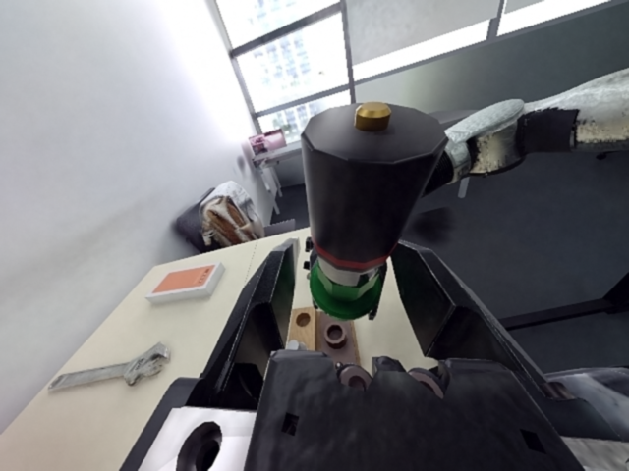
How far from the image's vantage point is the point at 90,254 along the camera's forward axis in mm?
517

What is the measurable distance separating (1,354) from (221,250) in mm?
436

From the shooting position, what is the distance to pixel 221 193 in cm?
93.3

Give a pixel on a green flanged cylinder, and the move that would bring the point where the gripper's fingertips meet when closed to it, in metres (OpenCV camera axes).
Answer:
[360, 305], offset (0.008, 0.037, 0.000)

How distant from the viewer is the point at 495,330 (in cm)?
4.6

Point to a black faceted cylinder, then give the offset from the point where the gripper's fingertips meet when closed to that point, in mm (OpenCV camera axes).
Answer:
[374, 206], offset (-3, -9, -61)

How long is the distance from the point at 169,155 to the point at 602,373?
4.729 ft

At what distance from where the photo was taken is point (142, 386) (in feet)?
1.087

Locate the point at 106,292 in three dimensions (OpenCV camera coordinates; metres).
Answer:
(-0.594, 0.164, 0.529)

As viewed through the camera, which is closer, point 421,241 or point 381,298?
point 381,298

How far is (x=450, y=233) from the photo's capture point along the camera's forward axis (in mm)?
1497

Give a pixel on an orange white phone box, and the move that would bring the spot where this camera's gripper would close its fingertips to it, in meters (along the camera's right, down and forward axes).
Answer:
(198, 286), offset (-0.316, 0.128, 0.370)

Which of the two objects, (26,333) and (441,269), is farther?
(26,333)

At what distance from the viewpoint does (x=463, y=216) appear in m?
1.625

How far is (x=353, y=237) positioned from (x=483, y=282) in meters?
1.471

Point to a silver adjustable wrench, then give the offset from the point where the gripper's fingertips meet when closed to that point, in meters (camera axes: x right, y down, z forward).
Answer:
[140,369], offset (-0.341, 0.246, 0.239)

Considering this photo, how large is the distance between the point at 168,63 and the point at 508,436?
1.761 m

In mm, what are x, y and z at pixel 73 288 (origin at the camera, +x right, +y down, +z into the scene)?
(-605, 134, 464)

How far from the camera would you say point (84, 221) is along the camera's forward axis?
20.50 inches

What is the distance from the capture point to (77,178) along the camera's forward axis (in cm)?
53.1

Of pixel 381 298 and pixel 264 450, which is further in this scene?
pixel 381 298
